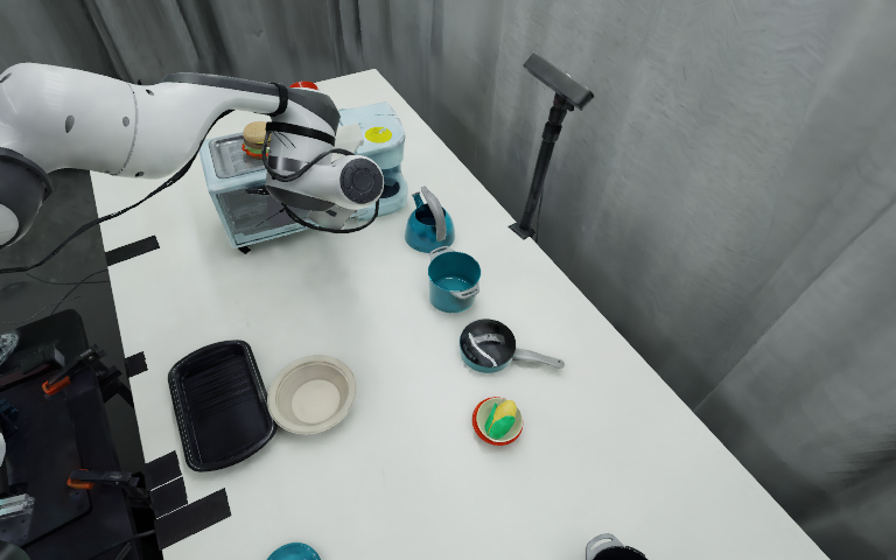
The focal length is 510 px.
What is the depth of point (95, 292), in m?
2.057
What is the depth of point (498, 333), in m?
1.020
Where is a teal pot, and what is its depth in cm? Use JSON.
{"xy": [443, 294], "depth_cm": 104.5}
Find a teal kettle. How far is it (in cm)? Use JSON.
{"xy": [435, 233], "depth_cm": 117.4}
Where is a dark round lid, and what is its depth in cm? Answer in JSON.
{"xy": [490, 340], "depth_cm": 99.6}
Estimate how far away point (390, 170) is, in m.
1.323
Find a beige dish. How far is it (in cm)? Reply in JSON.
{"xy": [299, 386], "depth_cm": 97.0}
